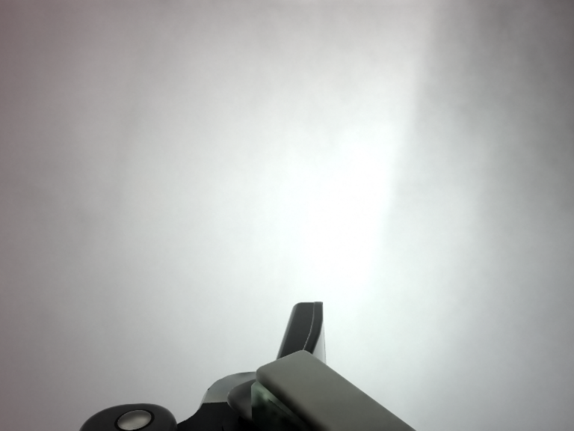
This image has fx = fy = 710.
the surface at (x=412, y=164) horizontal side vs hand: Left.
the surface at (x=519, y=140) horizontal side vs hand: Right.
the surface at (x=412, y=164) depth from viewpoint: 30.3cm.
